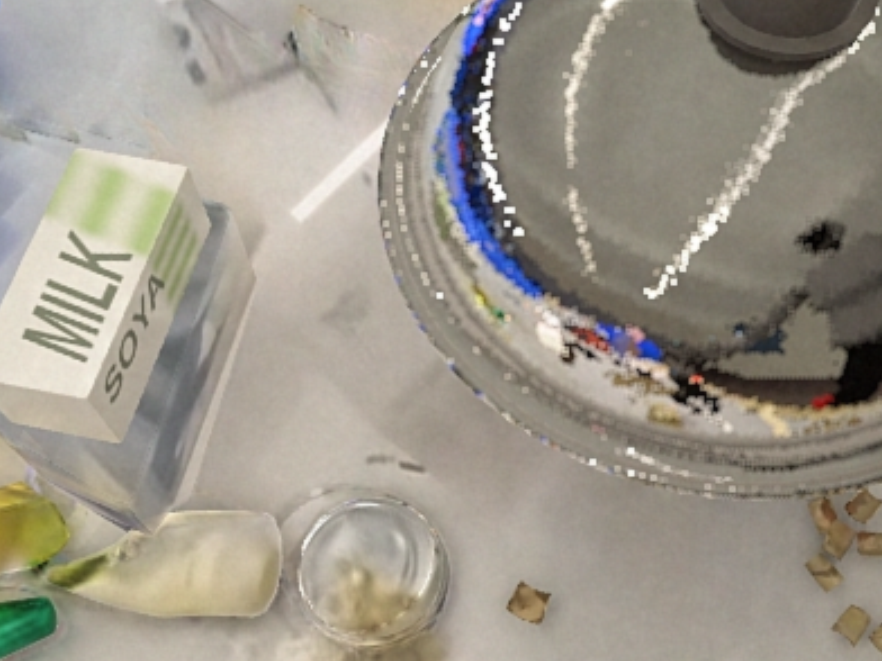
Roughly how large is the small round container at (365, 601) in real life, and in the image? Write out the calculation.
Real span ~ 7.0 cm
Edge pixels: (319, 628), (427, 520)
Span in the image = sqrt((427 - 319)**2 + (628 - 520)**2) = 153 px
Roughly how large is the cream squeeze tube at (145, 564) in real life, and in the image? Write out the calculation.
Real span ~ 10.3 cm
Edge pixels: (65, 564), (281, 564)
Span in the image = 281 - 65 = 216 px
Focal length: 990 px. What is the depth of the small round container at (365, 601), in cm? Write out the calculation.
Distance from the camera = focal length * real span / span in the image = 990 * 7.0 / 153 = 45.3 cm
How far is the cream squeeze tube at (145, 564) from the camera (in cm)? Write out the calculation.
Distance from the camera = focal length * real span / span in the image = 990 * 10.3 / 216 = 47.2 cm
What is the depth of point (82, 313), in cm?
41.2
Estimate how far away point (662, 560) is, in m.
0.46
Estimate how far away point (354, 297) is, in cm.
54.1
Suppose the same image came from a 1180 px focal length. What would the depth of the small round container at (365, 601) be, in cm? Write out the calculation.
Distance from the camera = focal length * real span / span in the image = 1180 * 7.0 / 153 = 54.0 cm
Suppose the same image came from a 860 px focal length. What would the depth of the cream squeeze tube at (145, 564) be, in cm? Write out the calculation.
Distance from the camera = focal length * real span / span in the image = 860 * 10.3 / 216 = 41.0 cm
